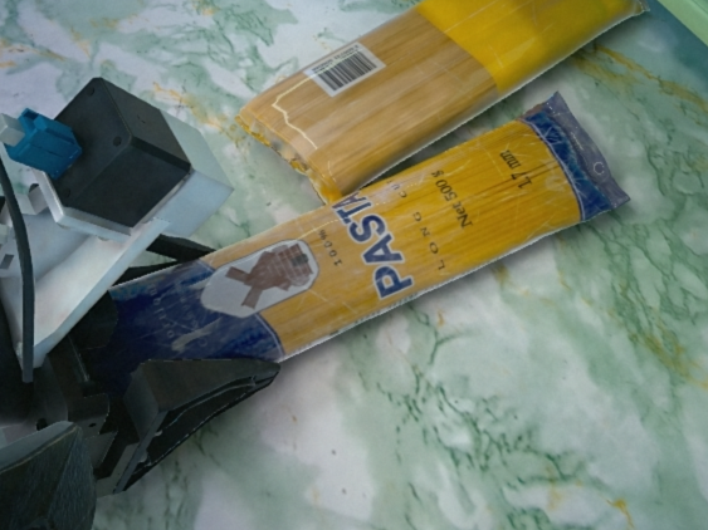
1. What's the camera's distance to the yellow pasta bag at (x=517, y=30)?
About 0.411 metres.
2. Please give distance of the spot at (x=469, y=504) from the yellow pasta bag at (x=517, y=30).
About 0.269 metres.
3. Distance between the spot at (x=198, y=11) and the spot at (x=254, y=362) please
About 0.277 metres.
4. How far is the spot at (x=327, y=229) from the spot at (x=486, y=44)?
About 0.157 metres.
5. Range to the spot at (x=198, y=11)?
About 0.483 metres.
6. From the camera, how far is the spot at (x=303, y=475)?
About 0.307 metres.
